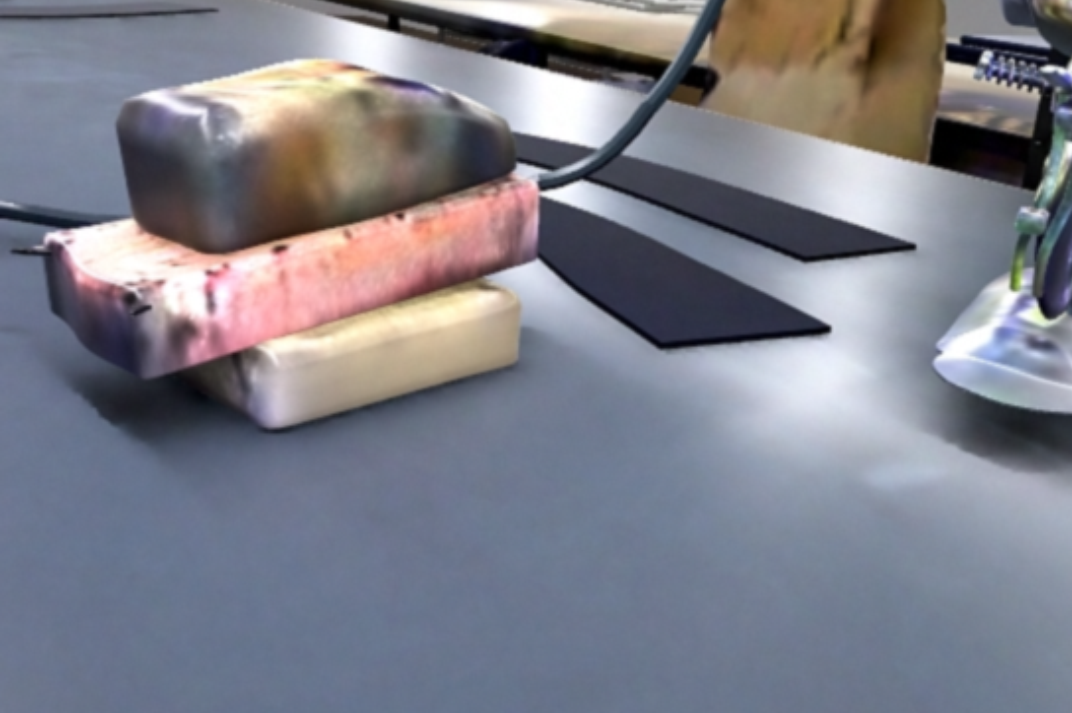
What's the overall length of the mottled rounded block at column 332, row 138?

about 10.9 cm

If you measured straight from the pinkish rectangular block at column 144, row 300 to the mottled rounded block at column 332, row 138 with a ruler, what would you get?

about 7.0 cm

